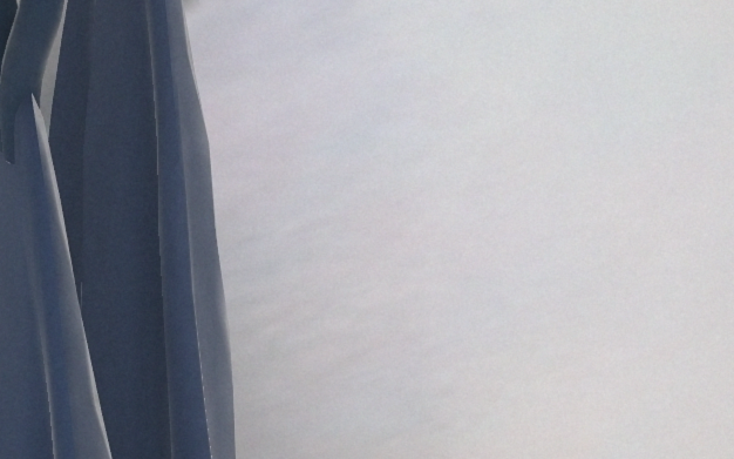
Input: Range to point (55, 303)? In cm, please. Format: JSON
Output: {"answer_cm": 29.6}
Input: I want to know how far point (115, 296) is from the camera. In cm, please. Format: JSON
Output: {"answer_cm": 37.7}
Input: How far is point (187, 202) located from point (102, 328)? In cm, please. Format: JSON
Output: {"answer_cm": 3.2}
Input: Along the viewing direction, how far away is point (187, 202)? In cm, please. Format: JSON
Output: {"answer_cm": 35.5}
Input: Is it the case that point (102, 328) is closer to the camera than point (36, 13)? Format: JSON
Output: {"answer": false}
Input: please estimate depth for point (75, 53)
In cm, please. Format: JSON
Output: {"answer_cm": 37.5}
